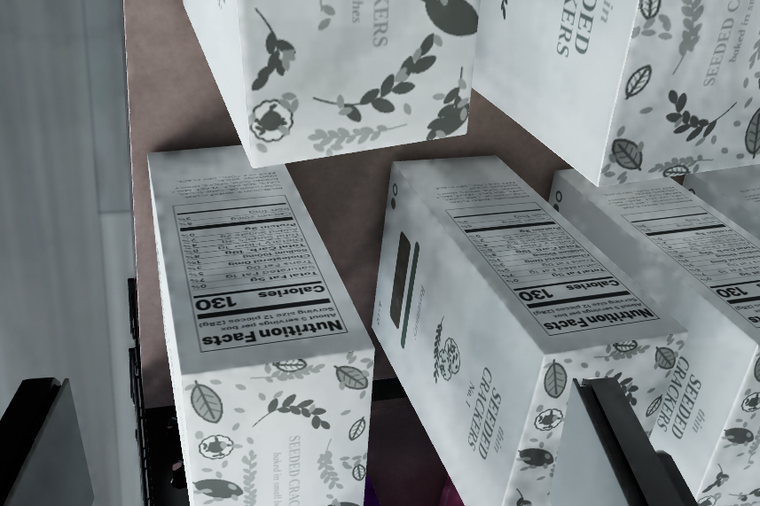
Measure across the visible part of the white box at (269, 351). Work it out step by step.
Real size ~ 7.8 cm
Edge pixels: (168, 361), (371, 341)
Apparent size = sqrt((371 - 168)**2 + (361 - 341)**2) = 204 px
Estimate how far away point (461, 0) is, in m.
0.198
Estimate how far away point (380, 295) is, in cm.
46.1
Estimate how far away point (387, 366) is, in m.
0.508
